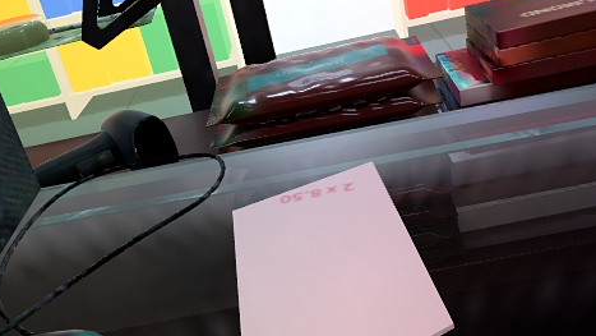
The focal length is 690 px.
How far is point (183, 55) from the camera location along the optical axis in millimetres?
988

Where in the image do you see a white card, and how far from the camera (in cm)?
[304, 281], 26.3 cm

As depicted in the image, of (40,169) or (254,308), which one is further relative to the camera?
(40,169)

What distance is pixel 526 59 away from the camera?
0.385 metres

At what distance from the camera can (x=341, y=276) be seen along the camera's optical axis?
26.1 cm

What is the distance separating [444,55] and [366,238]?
0.215m

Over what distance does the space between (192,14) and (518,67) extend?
65.9 cm

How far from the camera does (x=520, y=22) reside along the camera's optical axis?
1.263ft

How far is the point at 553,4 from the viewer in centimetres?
40.1

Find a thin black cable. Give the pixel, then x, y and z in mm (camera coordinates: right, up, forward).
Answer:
[32,309], at (-109, -58, 280)

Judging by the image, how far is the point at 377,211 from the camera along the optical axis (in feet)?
0.979

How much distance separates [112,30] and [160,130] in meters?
0.168

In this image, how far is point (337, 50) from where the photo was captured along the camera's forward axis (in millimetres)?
442

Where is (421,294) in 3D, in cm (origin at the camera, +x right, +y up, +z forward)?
(4.4, -4.5, 24.2)

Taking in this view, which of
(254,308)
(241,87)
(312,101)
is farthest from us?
(241,87)

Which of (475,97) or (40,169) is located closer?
(475,97)

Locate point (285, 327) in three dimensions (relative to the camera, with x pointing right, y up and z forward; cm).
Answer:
(-0.4, -5.6, 24.1)

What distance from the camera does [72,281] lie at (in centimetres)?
29.4

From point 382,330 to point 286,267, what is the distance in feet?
0.187
